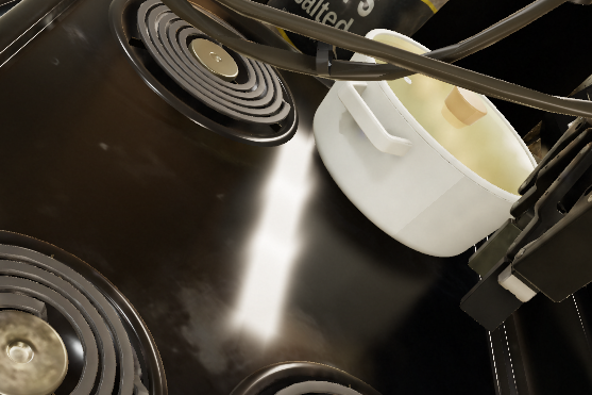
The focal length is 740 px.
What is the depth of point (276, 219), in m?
0.65
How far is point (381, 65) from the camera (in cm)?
21.0
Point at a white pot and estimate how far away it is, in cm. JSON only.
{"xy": [412, 214], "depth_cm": 70.2}
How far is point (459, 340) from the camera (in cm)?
71.0
